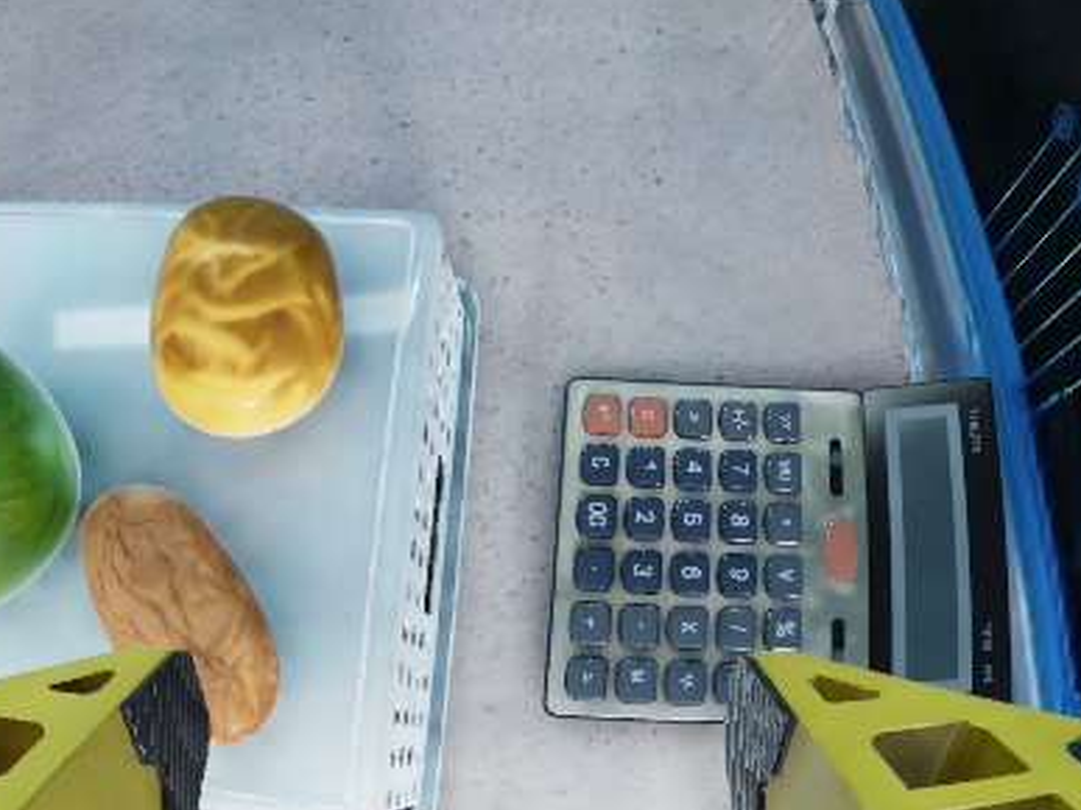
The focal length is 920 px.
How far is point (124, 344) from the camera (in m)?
0.34
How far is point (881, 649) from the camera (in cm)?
33.9
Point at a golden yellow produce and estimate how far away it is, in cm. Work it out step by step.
Position in the image: (233, 294)
Opposite edges: (245, 196), (245, 435)
Span in pixels = 435 - 196 = 239 px
Real span ≈ 7.9 cm
Distance = focal length * real span / span in pixels = 920 * 7.9 / 239 = 30.4 cm
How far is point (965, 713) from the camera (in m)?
0.07
